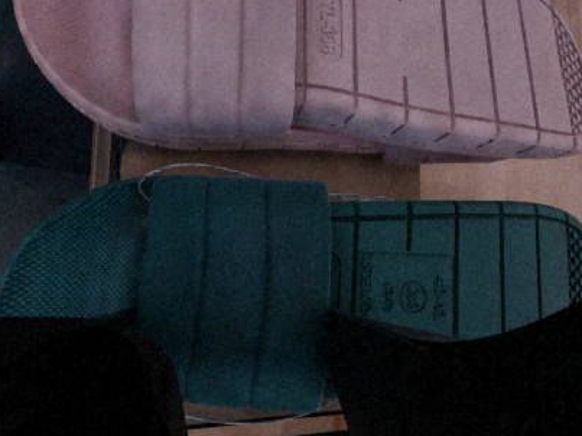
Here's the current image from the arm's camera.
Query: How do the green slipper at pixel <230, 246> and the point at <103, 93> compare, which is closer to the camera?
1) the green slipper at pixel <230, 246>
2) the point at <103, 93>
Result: 1
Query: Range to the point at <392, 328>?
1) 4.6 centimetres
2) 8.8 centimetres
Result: 2
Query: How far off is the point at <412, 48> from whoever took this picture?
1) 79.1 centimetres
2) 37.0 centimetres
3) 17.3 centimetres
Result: 3
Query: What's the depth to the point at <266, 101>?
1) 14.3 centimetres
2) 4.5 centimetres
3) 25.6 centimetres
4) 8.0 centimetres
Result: 1
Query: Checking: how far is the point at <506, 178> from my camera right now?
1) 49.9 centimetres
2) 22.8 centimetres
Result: 1
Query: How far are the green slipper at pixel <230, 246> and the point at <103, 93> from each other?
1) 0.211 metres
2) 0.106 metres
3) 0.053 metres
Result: 2
